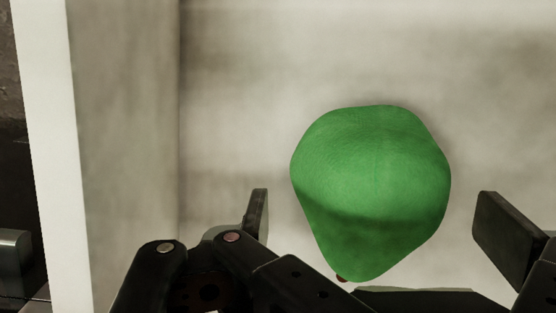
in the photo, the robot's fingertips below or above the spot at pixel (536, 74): below
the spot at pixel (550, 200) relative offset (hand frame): 10.3 centimeters to the right, 1.4 centimeters down and 3.0 centimeters forward
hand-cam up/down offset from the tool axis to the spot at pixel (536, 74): 5.1 centimeters up
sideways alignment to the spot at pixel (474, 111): 5.6 centimeters to the right
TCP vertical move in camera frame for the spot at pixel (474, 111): up
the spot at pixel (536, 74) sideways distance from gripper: 8.1 centimeters to the right
